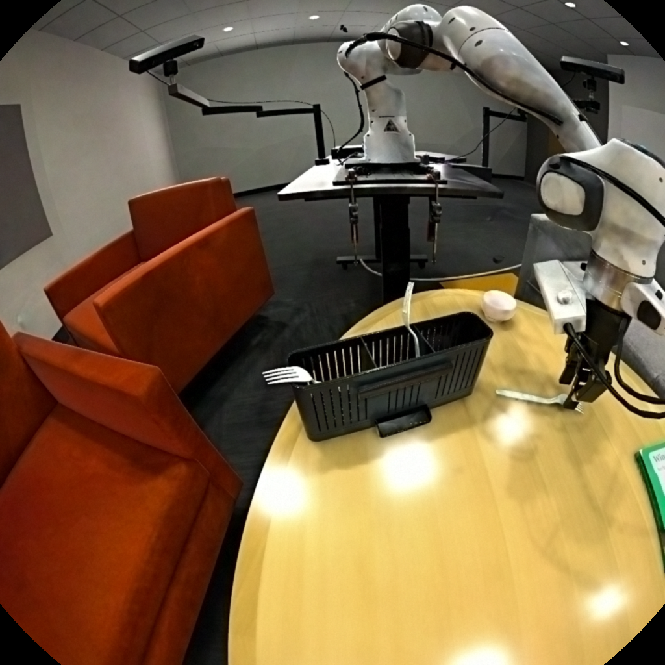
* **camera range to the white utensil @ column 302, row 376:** 31.9cm
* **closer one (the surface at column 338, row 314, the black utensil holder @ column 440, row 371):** The black utensil holder @ column 440, row 371
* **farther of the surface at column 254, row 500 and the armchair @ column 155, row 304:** The armchair @ column 155, row 304
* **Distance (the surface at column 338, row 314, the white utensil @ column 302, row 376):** 125.5cm
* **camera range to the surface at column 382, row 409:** 36.0cm
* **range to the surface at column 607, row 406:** 32.9cm
